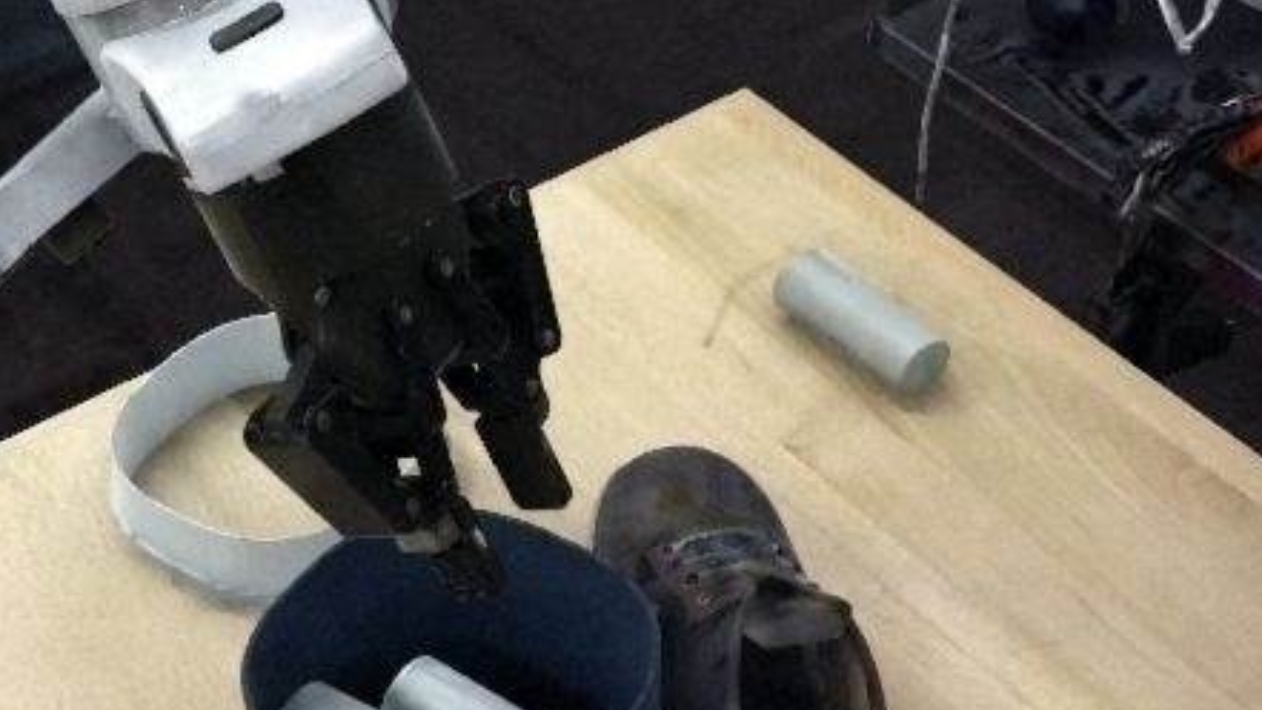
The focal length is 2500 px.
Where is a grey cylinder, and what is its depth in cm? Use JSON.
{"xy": [802, 296], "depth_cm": 108.2}
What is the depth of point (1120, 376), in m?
1.06
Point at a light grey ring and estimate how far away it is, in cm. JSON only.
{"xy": [204, 562], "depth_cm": 100.0}
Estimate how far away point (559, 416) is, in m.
1.07
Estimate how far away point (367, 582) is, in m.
0.92
